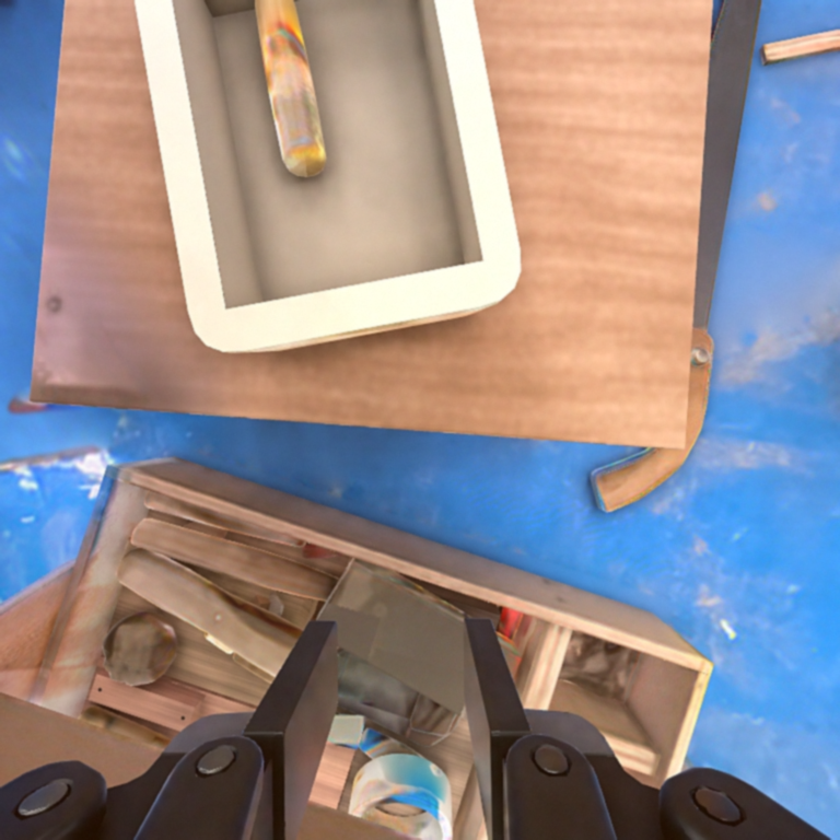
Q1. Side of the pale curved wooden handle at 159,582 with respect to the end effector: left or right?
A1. left

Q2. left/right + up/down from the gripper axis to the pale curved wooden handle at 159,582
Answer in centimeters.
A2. left: 19.2 centimeters, down: 5.4 centimeters

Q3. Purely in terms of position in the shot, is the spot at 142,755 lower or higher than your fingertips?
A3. lower

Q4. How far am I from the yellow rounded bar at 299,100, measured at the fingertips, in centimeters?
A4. 19.6 centimeters

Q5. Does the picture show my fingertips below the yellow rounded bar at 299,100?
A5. yep

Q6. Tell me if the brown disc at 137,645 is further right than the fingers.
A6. nope

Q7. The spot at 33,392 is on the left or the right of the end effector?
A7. left

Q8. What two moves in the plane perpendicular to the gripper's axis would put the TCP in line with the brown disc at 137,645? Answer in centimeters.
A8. left: 22.2 centimeters, down: 11.3 centimeters

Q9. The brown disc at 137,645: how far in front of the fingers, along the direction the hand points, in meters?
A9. 0.219 meters

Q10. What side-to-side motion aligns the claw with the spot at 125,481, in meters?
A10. left: 0.219 meters

